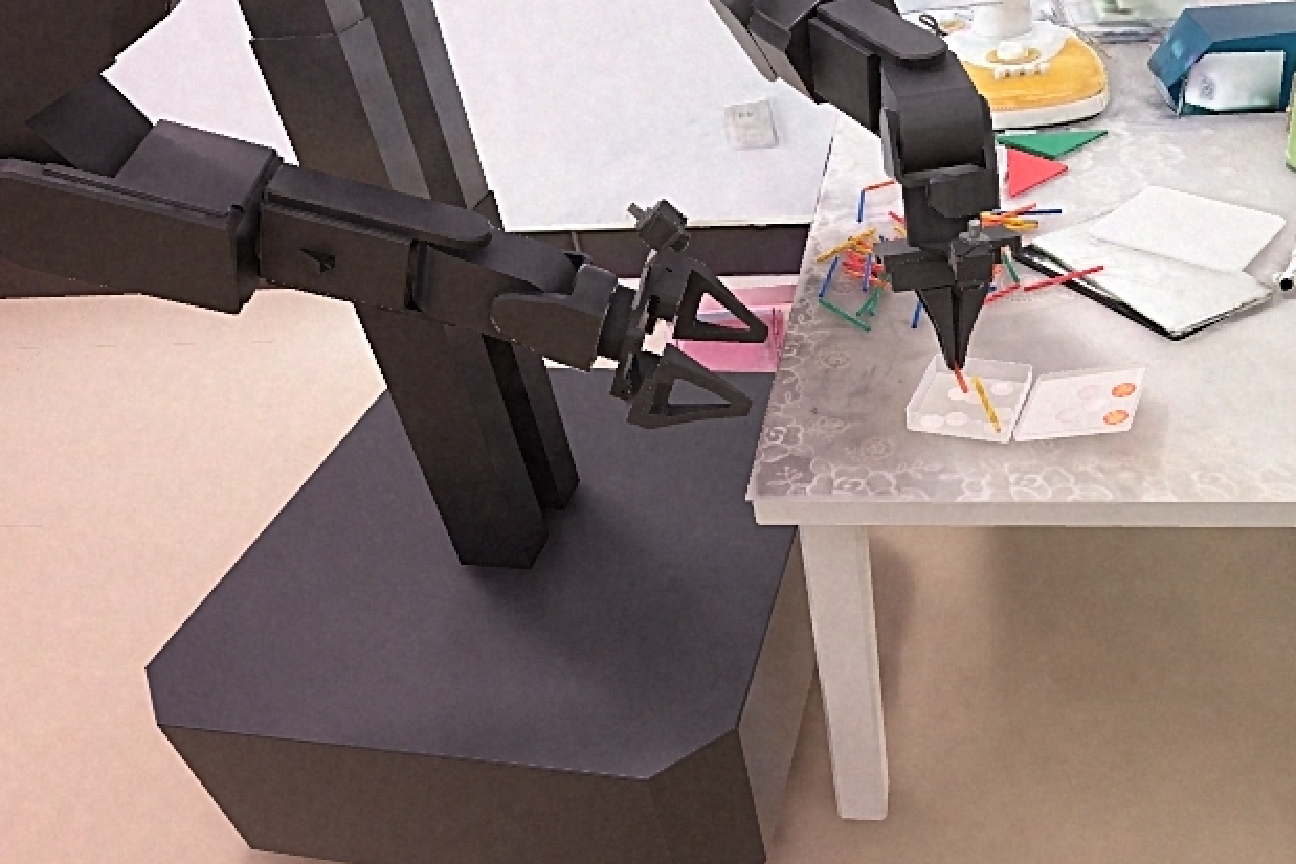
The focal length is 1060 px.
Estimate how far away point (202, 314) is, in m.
2.189
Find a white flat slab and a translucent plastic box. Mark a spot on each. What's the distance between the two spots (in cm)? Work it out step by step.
White flat slab: pixel (1144, 277), depth: about 96.8 cm
Translucent plastic box: pixel (964, 417), depth: about 84.9 cm
Difference across the image: about 22.8 cm
Depth difference = 96.8 - 84.9 = 11.9 cm
Straight-line distance = sqrt(difference across the image^2 + depth difference^2) = sqrt(22.8^2 + 11.9^2) = 25.7 cm
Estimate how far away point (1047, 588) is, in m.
1.330
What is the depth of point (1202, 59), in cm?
122.2
